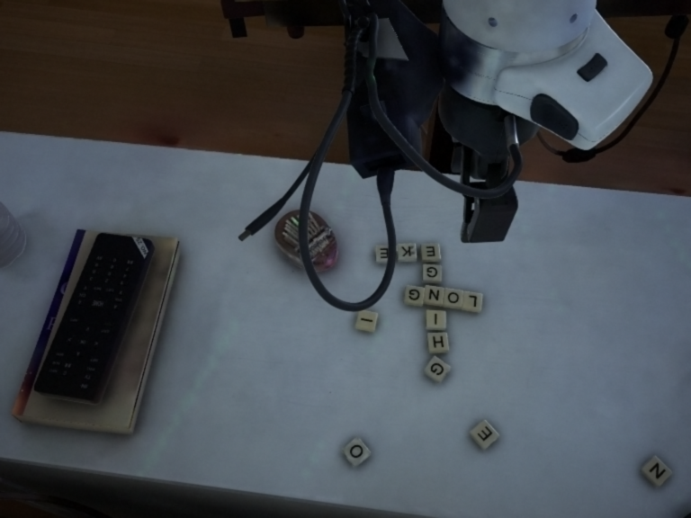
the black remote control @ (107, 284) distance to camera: 62 centimetres
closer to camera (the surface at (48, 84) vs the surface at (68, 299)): the surface at (68, 299)
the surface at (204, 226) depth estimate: 71 centimetres
